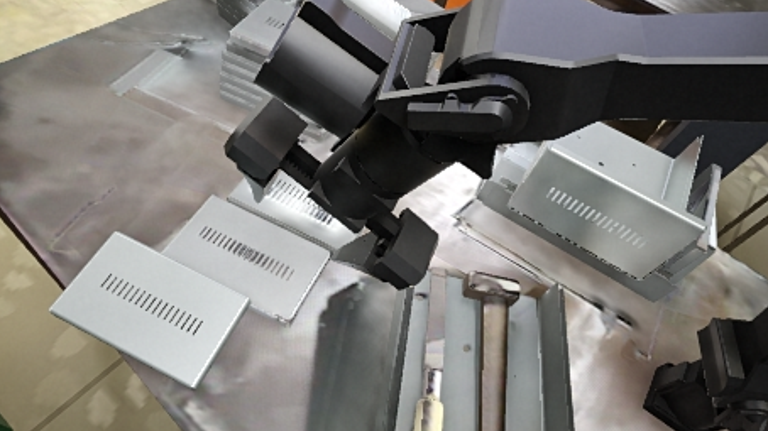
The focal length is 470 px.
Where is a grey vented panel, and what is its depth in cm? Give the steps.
Position in the image: (158, 276)
Edge pixels: (83, 270), (224, 346)
Apparent size = √((224 − 83)² + (346 − 270)²) = 160 px
Physical size ≈ 17.4 cm
Depth = focal length × physical size ÷ apparent size = 470 × 17.4 ÷ 160 = 51.1 cm
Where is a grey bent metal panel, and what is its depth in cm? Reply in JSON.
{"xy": [557, 169], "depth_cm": 51.4}
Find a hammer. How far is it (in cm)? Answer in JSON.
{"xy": [489, 430], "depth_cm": 46.7}
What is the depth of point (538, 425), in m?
0.501
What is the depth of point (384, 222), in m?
0.383
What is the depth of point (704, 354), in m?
0.445
